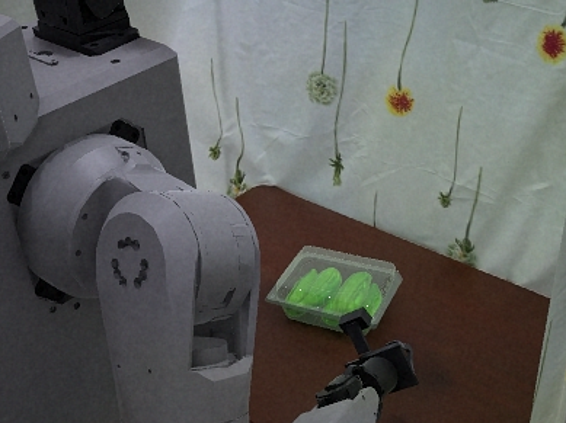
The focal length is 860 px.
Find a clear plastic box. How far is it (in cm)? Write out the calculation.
Pixel: (347, 284)
Endpoints: (280, 276), (389, 303)
Size in pixels = sqrt((389 - 280)**2 + (303 - 276)**2) = 112 px
True size ~ 21.2 cm
Depth = focal length * true size / size in pixels = 860 * 21.2 / 112 = 162.8 cm
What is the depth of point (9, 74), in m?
0.679
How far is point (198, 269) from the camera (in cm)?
69.9
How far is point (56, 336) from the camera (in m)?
0.846
